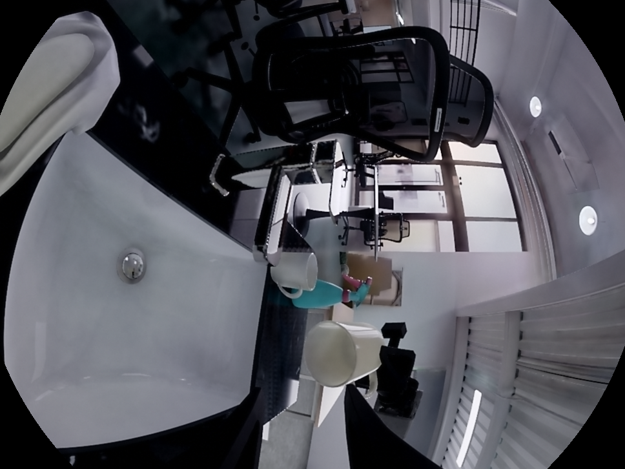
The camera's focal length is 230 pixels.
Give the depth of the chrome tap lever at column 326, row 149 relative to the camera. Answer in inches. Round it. 10 in
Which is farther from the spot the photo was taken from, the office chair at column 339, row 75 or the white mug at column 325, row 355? The office chair
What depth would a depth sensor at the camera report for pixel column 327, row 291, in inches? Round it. 22 in
